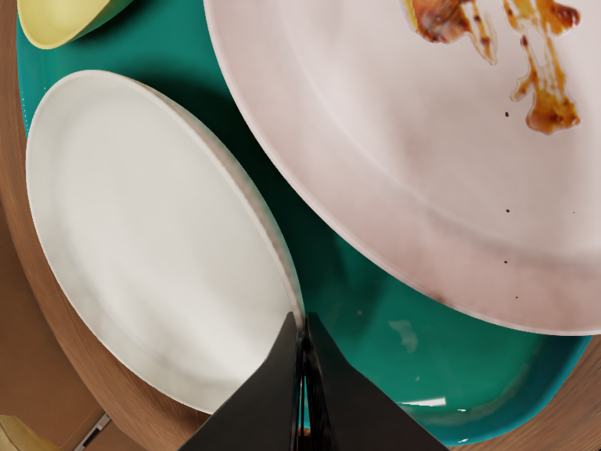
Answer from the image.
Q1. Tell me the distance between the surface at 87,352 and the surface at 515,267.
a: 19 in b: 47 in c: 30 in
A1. a

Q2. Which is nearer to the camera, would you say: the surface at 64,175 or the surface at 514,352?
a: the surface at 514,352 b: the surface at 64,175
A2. a

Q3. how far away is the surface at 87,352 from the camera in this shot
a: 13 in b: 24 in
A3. a

